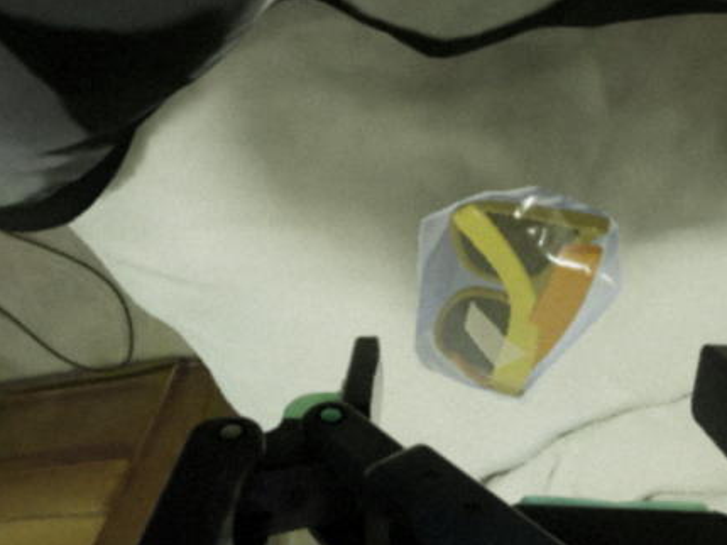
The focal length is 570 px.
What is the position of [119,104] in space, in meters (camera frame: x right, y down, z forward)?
(-0.056, -0.039, 0.132)

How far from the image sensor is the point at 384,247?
0.850 feet

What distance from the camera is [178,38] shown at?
0.114 metres

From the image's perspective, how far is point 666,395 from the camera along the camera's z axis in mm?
281

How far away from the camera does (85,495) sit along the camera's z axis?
1.039 m

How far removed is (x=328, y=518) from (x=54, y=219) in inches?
6.27

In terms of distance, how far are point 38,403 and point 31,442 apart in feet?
0.436

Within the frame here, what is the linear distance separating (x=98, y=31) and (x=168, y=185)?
15.4 cm

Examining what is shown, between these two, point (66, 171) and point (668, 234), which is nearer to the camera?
point (66, 171)

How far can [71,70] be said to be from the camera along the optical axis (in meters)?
0.116

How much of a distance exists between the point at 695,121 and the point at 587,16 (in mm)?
89

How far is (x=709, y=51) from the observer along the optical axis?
19.6 centimetres

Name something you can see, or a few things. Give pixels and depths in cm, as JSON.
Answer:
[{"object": "small clear plastic packet", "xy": [491, 253], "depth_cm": 17.0}]

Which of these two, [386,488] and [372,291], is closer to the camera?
[386,488]

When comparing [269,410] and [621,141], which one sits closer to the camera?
[621,141]

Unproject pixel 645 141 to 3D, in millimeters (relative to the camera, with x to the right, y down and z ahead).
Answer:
(106, -49, 213)

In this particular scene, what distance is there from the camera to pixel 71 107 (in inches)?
5.11

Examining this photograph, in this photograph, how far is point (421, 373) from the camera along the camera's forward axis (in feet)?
0.977
